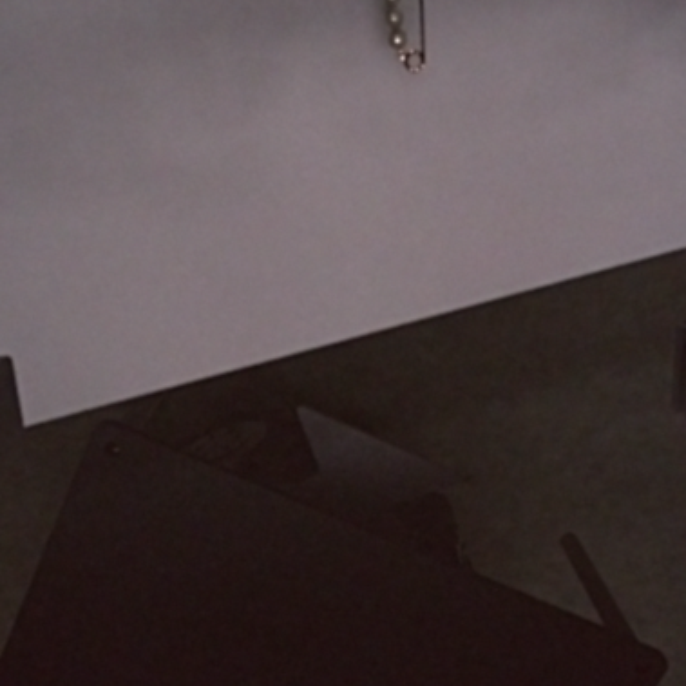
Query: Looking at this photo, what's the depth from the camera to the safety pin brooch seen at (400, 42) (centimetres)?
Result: 19.0 centimetres
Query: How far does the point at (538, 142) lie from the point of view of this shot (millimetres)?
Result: 203 millimetres
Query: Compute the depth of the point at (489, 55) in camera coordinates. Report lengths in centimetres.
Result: 19.6 centimetres
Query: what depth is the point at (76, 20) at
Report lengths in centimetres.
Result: 19.2 centimetres
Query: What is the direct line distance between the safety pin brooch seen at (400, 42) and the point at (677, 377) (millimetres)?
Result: 134 millimetres
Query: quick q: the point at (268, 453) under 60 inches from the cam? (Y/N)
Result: Y
